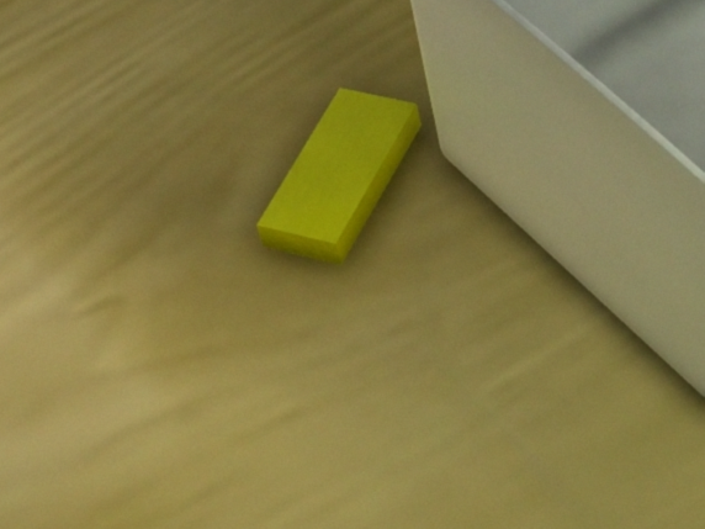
Q1. Find the depth of the yellow block at (x=356, y=181).
A1. The yellow block at (x=356, y=181) sits about 59.2 cm away.

Q2. Grasp planning: width of the yellow block at (x=356, y=181)?
A2. I'd estimate 2.1 cm.

